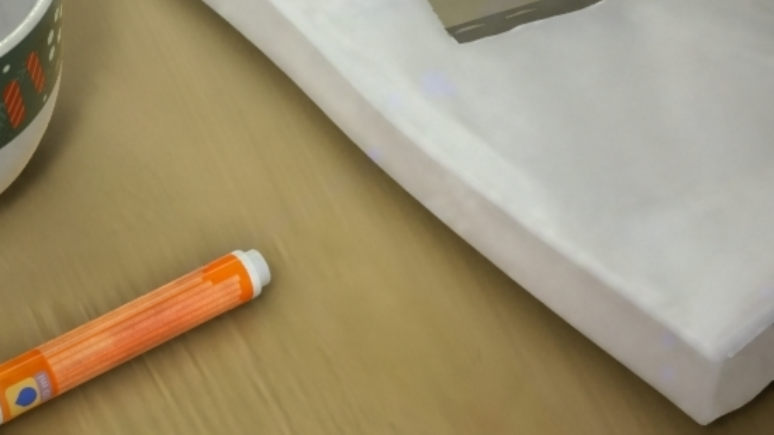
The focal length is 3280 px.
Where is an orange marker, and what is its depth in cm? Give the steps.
Position in the image: (92, 348)
Edge pixels: (108, 312), (131, 358)
Apparent size = √((131 - 108)² + (358 - 312)²) = 51 px
Physical size ≈ 1.6 cm
Distance from the camera = focal length × physical size / apparent size = 3280 × 1.6 / 51 = 102.9 cm
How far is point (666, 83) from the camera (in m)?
1.040
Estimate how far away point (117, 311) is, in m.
1.012
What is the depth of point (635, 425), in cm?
100.7
